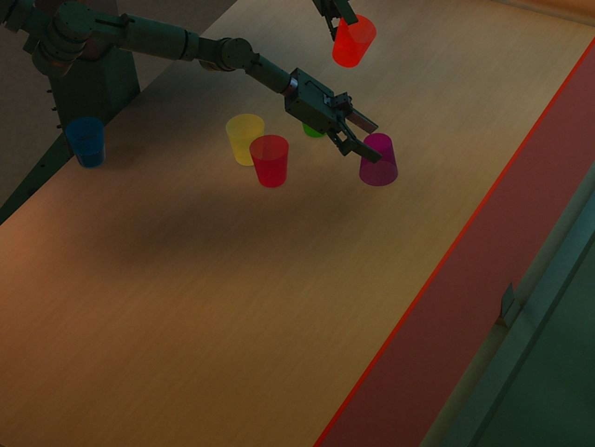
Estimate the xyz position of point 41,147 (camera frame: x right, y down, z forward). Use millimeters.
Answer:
(-787, -232, 3715)

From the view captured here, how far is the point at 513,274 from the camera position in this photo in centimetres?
201.2

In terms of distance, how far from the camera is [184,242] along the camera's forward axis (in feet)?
7.545

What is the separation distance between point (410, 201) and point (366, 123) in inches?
6.96

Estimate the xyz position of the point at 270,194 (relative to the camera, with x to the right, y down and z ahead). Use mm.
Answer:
(-53, -57, 2380)

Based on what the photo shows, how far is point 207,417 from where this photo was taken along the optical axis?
78.57 inches

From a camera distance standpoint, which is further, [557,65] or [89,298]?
[557,65]

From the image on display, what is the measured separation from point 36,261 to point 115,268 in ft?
0.524

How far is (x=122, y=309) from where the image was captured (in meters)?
2.185

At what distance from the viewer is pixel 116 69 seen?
259.9cm

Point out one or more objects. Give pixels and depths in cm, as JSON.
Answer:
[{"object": "red plastic cup", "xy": [266, 165], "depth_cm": 234.0}, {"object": "blue plastic cup", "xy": [92, 147], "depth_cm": 243.2}]

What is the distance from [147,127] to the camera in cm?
256.0

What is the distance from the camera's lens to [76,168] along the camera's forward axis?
8.139 ft

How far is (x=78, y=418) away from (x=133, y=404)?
9.4 centimetres

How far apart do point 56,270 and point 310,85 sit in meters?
0.589

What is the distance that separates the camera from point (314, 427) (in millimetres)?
1965

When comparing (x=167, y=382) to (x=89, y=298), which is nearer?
(x=167, y=382)

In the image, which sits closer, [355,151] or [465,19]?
[355,151]
